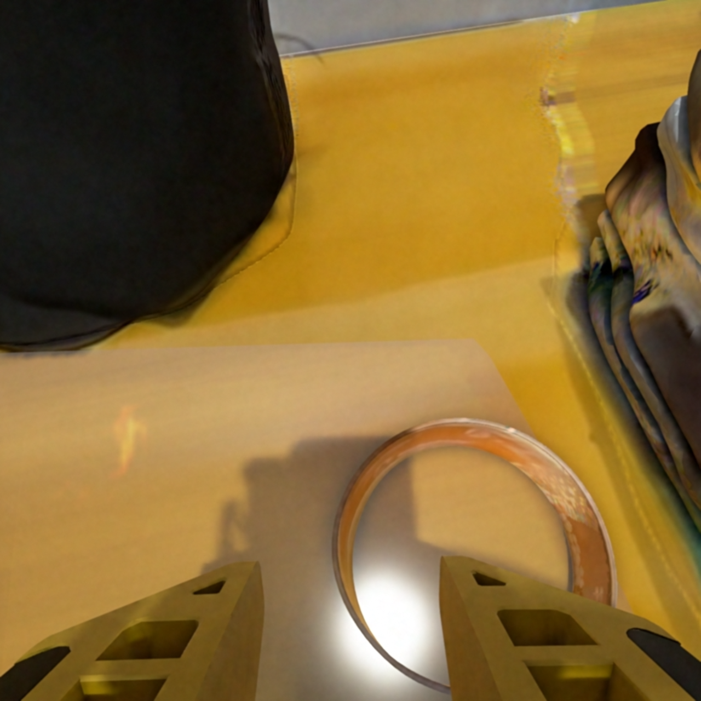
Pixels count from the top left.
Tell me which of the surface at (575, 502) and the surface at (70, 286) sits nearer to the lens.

The surface at (575, 502), by the look of it.

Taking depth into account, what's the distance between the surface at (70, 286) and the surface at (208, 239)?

It comes to 5.4 cm.

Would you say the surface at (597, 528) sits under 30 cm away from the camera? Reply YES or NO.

YES

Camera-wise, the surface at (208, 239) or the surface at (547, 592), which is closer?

Going with the surface at (547, 592).

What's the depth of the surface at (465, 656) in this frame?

Estimated at 6.8 cm.

